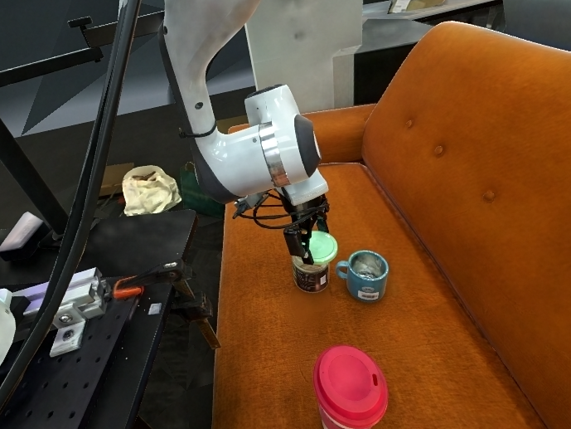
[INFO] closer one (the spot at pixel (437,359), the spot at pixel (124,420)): The spot at pixel (124,420)
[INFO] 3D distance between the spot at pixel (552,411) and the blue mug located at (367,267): 33.6 centimetres
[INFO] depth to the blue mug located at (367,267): 75.1 centimetres
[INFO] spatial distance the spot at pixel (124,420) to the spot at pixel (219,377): 38.9 centimetres
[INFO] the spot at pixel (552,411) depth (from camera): 52.6 centimetres
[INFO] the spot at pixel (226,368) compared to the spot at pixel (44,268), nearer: The spot at pixel (44,268)
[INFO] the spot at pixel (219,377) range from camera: 66.1 centimetres
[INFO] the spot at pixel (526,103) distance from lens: 61.7 centimetres
